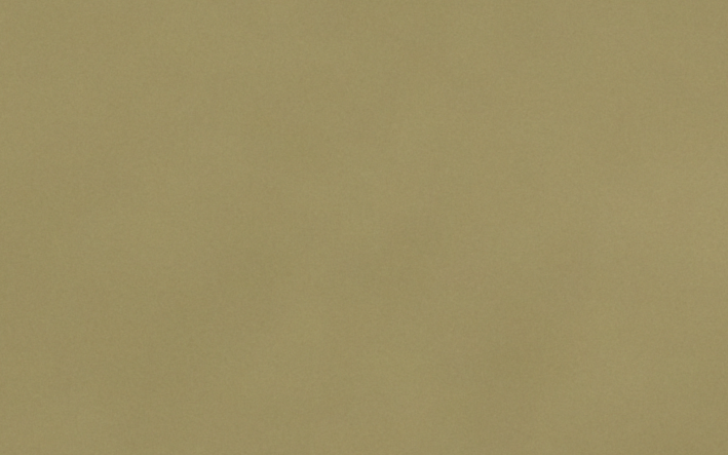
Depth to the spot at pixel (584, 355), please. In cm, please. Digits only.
4.6
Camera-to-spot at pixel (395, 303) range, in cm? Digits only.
4.7
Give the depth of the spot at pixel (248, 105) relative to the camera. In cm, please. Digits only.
5.1
